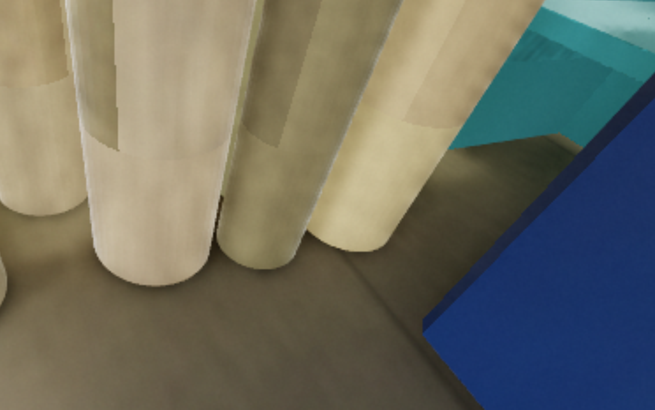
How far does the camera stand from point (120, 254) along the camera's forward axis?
29.4 centimetres

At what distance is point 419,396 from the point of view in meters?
0.337

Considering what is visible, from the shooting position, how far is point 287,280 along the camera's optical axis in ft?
1.253

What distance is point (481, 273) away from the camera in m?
0.330

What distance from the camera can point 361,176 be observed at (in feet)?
1.292

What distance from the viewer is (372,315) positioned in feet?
1.267

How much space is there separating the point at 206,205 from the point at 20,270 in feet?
0.568

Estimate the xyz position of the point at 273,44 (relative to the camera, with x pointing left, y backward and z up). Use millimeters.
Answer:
(44, -273, 96)

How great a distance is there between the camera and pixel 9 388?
0.686 ft

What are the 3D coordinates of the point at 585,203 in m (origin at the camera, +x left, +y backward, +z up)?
(-0.130, -0.281, -0.006)

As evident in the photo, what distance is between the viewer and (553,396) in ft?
0.986

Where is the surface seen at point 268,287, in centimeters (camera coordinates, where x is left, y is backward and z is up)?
(6.3, -36.6, -8.1)

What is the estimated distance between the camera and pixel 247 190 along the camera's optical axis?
0.331 m
